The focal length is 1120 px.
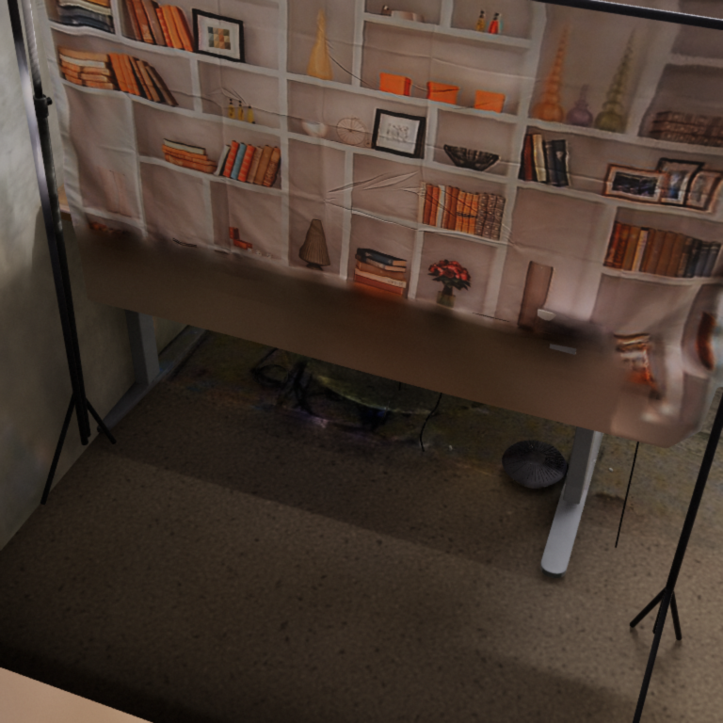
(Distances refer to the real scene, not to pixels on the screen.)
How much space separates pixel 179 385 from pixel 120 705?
3.926 feet

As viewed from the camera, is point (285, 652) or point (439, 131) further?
point (285, 652)

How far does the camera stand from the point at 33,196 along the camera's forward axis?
2878mm

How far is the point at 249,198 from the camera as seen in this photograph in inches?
102.98

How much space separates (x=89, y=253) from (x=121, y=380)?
2.417ft

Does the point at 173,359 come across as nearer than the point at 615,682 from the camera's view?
No

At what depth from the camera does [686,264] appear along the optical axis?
92.23 inches

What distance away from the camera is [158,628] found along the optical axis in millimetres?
2944

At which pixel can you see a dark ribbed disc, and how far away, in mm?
(523, 468), 3337 mm

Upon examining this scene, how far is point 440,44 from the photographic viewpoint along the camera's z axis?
7.318ft

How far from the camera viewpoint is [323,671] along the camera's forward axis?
2.849m

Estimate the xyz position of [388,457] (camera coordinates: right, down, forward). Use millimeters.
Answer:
(82, 295, 3439)

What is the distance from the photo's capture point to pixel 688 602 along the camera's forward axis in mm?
3033

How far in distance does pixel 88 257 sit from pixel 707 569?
1885 millimetres

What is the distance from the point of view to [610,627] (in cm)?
296.6

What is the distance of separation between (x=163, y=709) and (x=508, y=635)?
901 millimetres

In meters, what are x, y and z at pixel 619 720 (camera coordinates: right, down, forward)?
(0.633, 0.880, 2.753)

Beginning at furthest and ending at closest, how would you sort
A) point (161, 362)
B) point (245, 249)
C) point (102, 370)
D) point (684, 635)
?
point (161, 362) > point (102, 370) > point (684, 635) > point (245, 249)
